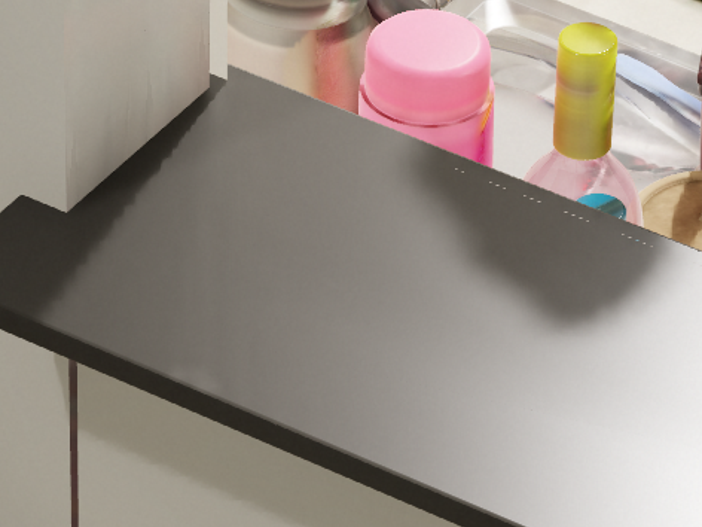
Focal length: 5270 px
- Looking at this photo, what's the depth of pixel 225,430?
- 2.73 meters
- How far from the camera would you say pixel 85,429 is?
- 2.79 meters
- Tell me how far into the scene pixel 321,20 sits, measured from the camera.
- 2.92 meters
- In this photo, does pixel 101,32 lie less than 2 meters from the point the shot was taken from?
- No
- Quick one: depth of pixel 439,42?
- 2.84 meters
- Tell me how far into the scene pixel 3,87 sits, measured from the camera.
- 2.68 meters
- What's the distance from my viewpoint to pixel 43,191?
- 2.71 meters
